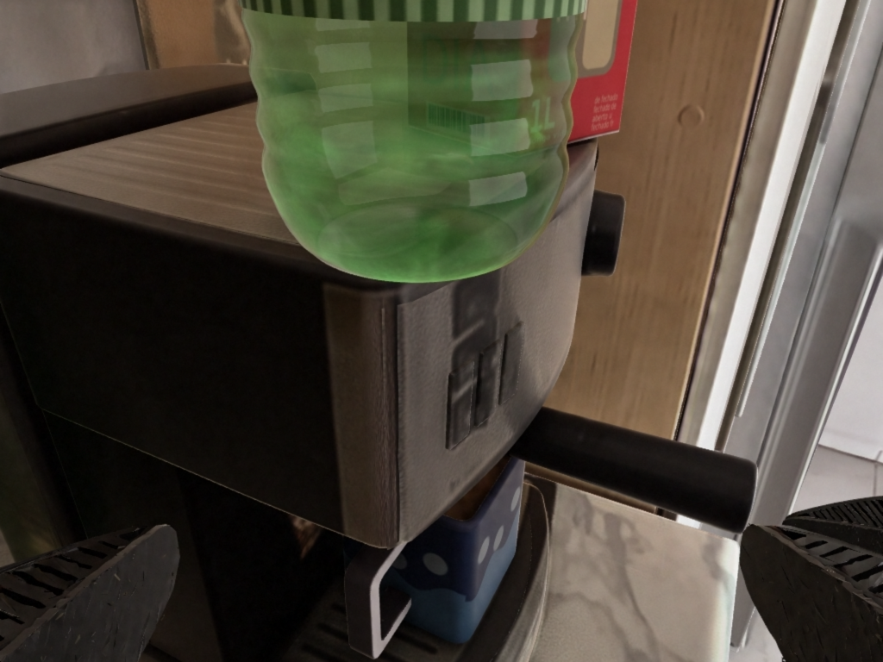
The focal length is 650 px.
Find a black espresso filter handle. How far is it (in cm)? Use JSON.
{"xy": [699, 485], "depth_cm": 25.7}
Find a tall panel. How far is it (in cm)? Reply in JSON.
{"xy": [725, 369], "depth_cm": 48.3}
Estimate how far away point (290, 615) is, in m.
0.348
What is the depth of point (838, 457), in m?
1.777
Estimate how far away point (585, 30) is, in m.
0.251
